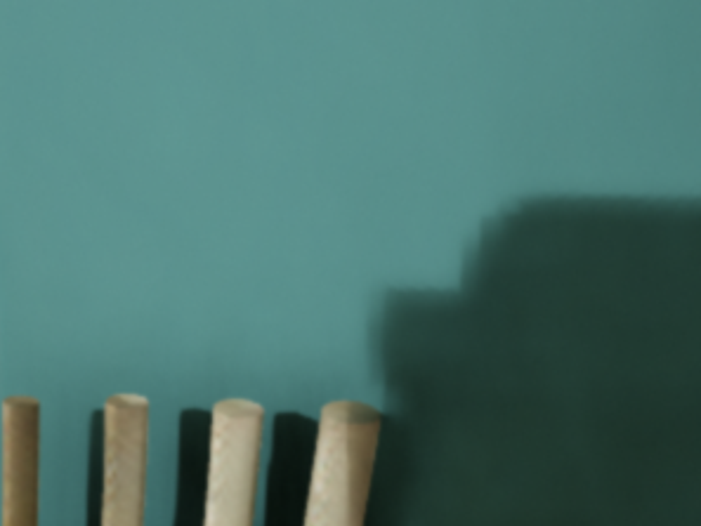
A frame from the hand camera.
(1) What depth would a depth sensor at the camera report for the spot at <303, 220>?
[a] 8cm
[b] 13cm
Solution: [a]
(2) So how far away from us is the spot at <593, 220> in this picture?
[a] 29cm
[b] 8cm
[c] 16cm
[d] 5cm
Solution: [b]
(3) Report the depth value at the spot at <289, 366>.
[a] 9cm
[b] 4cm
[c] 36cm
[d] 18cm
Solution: [a]
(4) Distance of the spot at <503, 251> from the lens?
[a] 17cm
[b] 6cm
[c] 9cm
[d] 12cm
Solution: [c]
